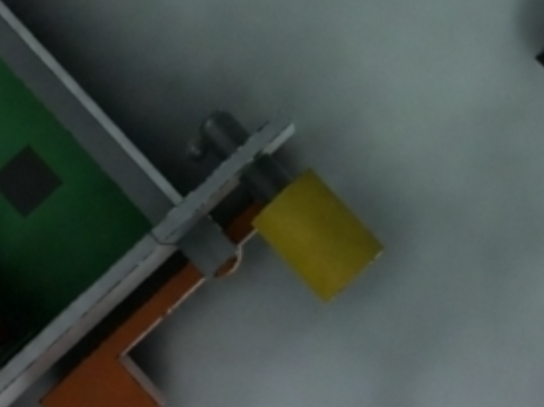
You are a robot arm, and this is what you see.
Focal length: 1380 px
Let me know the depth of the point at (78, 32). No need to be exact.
Approx. 27 cm
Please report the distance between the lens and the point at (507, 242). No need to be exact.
Approx. 27 cm
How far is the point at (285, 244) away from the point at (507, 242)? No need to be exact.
Approx. 5 cm
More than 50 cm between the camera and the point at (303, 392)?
Nope
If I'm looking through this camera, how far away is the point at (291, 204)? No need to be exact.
Approx. 23 cm
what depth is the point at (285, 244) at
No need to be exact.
Approx. 23 cm
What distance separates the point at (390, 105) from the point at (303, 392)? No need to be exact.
Approx. 6 cm
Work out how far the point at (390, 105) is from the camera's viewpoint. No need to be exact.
Approx. 27 cm
